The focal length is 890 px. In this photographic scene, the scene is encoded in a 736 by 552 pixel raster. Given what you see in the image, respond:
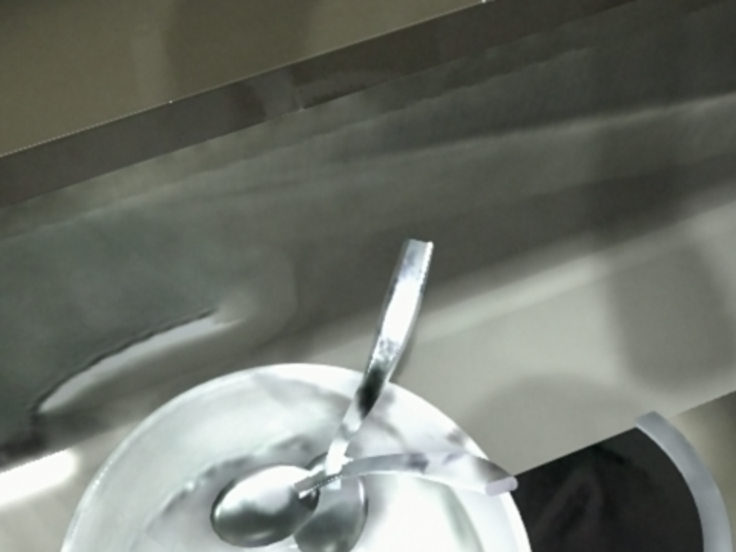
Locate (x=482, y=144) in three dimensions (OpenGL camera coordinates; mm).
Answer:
(42, 48, -340)

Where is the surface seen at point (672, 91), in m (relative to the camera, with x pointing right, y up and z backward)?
(0.118, 0.072, -0.365)

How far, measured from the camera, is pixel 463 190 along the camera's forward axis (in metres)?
0.36

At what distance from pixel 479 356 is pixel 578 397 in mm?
49

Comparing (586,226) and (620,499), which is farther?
(586,226)

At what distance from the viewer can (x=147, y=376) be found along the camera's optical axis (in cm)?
37.4

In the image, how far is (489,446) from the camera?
0.40 m

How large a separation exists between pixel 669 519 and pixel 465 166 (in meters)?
0.18

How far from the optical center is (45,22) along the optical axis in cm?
25.9

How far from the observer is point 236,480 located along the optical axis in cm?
35.6

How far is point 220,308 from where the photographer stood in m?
0.36

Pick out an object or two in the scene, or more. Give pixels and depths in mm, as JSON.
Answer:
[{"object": "metal utensil", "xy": [410, 295], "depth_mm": 323}]

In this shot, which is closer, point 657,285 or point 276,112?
point 276,112

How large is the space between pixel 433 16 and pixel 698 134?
0.19 metres

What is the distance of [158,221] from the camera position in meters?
0.30

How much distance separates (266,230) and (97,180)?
0.07 meters

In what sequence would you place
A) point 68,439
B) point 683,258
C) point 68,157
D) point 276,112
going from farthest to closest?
point 683,258 → point 68,439 → point 276,112 → point 68,157

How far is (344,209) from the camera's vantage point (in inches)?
13.24
